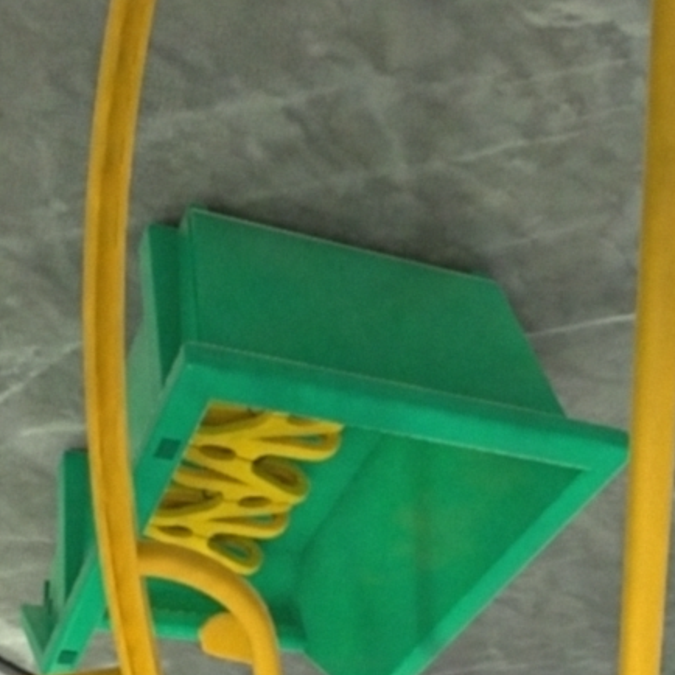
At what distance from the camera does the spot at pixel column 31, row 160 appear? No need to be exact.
11 inches
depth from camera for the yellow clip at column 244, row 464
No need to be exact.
14 inches
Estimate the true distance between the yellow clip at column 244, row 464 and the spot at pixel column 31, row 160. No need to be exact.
5 inches
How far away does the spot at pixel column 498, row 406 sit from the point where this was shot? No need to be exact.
10 inches
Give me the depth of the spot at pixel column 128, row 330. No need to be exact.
13 inches
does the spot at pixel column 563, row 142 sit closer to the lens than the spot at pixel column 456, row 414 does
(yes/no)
no
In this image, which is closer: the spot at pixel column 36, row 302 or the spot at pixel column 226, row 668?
the spot at pixel column 36, row 302
